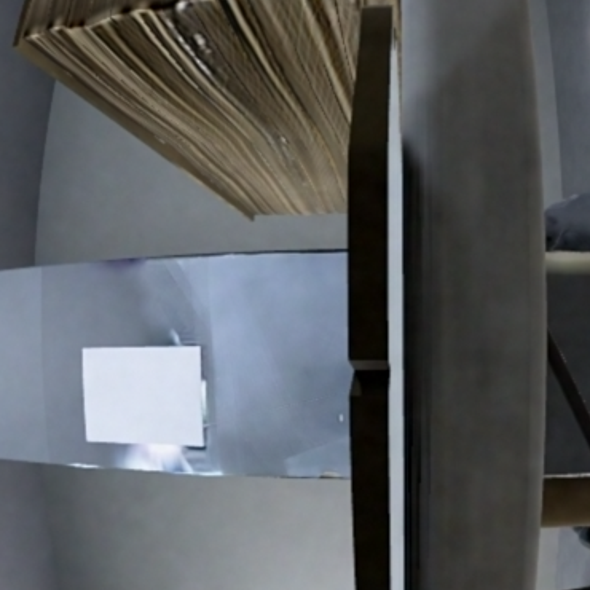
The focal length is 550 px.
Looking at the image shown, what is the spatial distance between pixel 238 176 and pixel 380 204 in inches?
20.74

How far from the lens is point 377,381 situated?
64 mm

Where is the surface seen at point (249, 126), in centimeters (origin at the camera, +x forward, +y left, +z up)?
(42.8, 3.9, 13.3)

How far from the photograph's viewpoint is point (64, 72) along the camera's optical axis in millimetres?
314

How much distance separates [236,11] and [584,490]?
783 millimetres

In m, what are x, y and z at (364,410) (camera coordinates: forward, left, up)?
(0.061, -0.008, -0.013)

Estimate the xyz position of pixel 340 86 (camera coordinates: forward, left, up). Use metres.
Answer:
(0.360, -0.026, 0.142)

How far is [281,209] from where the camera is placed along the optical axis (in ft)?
2.38

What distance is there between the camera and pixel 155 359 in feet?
2.72

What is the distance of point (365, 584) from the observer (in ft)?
0.20

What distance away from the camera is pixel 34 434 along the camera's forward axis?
0.87m

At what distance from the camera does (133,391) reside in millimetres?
834

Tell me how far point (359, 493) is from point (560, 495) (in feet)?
2.66

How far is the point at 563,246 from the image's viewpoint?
1.22 m

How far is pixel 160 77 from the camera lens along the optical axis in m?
0.33
